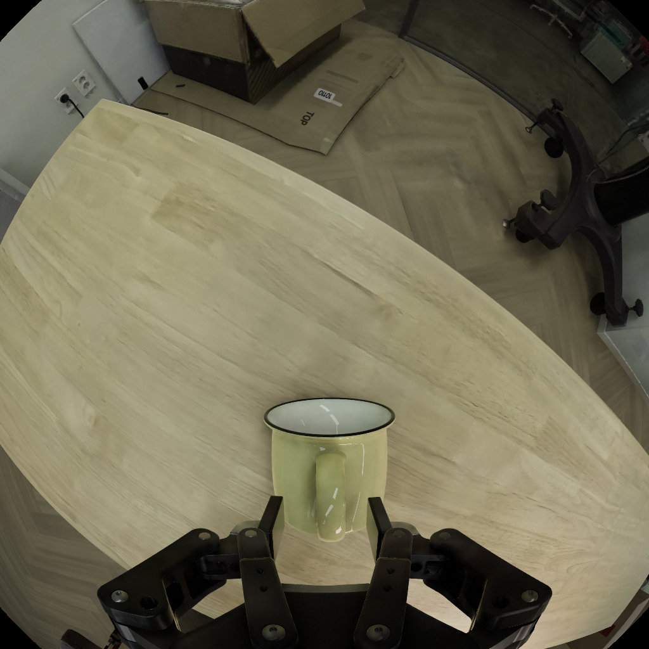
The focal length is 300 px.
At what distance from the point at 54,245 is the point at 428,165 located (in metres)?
1.237

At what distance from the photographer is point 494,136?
3.631 feet

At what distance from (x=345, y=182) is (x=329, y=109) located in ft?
1.258

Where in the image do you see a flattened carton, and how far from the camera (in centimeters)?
(333, 74), 105.0 centimeters

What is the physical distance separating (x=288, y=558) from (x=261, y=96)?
146.1 cm

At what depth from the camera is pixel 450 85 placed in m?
1.120

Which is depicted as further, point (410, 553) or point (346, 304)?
point (346, 304)

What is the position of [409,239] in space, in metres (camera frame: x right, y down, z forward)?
(0.084, -0.085, 0.279)

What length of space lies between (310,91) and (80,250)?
1.245m

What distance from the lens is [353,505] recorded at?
0.169 m

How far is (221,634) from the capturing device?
4.5 cm

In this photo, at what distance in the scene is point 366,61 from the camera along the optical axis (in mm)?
1077

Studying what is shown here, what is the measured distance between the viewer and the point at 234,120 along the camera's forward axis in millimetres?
1002

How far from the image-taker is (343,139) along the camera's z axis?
1.029 metres

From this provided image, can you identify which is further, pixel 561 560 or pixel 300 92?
pixel 300 92

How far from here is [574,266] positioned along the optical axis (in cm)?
108.3

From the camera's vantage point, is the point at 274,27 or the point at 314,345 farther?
the point at 274,27

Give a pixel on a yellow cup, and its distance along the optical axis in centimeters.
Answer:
[325, 498], 13.4 centimeters

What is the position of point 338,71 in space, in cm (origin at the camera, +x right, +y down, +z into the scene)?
(6.8, -121.0, 105.5)
